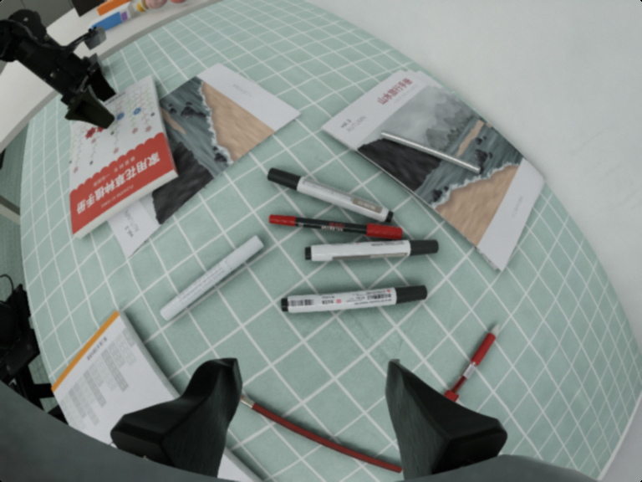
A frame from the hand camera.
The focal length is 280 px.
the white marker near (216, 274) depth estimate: 25 cm
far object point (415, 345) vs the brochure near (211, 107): the brochure near (211, 107)
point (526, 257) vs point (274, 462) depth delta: 8 cm
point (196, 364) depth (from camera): 24 cm
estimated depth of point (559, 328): 26 cm
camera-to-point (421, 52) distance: 38 cm
